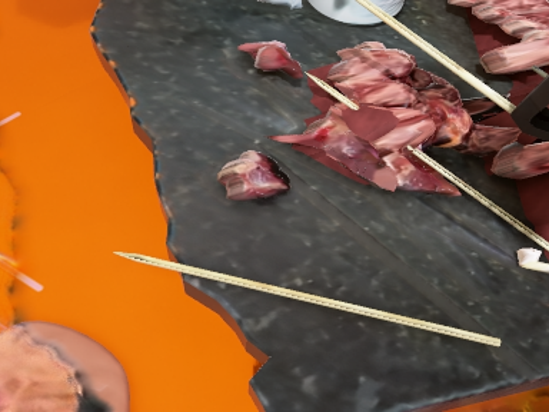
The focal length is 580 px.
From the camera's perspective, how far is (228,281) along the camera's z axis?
0.362m

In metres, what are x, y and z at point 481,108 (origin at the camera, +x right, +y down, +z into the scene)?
(0.160, -0.076, 0.446)

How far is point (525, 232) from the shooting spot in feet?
1.276

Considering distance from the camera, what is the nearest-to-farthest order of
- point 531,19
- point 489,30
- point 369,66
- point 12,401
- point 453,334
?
point 453,334 → point 12,401 → point 369,66 → point 531,19 → point 489,30

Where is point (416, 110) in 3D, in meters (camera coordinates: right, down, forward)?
(0.100, -0.067, 0.408)

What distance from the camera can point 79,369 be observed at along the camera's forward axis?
413 mm

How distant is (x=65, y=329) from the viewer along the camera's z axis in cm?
43.4

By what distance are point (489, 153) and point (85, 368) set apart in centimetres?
33.0

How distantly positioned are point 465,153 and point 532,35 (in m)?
0.116

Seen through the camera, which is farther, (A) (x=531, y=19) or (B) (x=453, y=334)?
(A) (x=531, y=19)

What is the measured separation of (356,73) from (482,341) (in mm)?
217

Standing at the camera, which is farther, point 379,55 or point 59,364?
point 379,55

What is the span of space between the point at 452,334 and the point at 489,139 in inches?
6.34

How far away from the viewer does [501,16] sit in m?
0.482

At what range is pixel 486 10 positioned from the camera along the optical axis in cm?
49.0

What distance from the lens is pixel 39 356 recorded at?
16.40 inches

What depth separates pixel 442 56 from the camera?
34.6 cm

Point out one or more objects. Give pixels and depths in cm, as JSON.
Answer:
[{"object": "bamboo skewer", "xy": [472, 82], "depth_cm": 34.0}]
